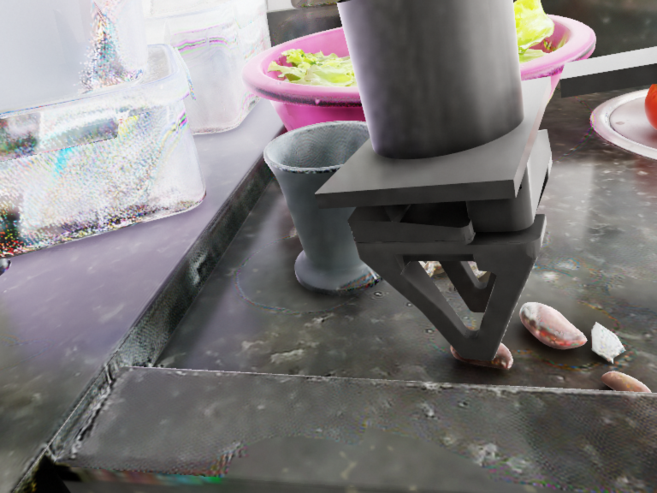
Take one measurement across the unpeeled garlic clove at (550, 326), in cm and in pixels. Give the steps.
Physical size ≈ 1.7 cm
Edge pixels: (538, 340), (561, 315)
Apparent size = √((561 − 538)² + (340 − 315)²) = 34 px
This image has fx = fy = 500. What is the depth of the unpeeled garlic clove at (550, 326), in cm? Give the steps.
Depth = focal length × physical size / apparent size = 500 × 1.7 / 34 = 25.0 cm
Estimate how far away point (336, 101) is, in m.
0.354
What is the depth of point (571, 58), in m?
0.361
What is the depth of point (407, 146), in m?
0.172
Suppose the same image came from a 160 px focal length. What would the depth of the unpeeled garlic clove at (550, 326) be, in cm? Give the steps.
Depth = focal length × physical size / apparent size = 160 × 1.7 / 34 = 8.0 cm
